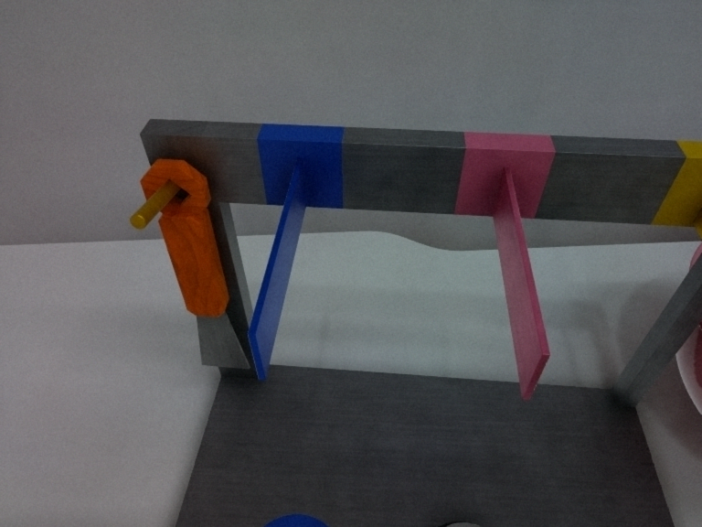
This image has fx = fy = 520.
The depth of point 605,296 is 327 mm.
Judging by eye, point 343,130 is 173 mm from the camera.
Between point 359,85 and point 228,436, the one that lies farther from the camera is point 359,85.
A string stretched from point 228,436 to point 547,404 would measure 162 mm.
